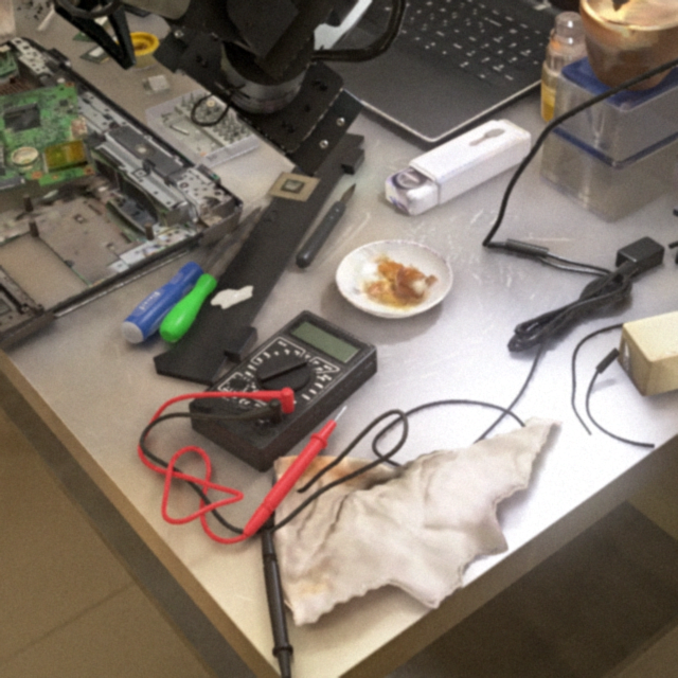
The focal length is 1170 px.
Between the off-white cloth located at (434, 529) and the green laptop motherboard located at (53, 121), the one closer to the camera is the off-white cloth.
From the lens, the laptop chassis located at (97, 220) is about 97.7 cm away.
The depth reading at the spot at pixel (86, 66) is 117.0 cm.
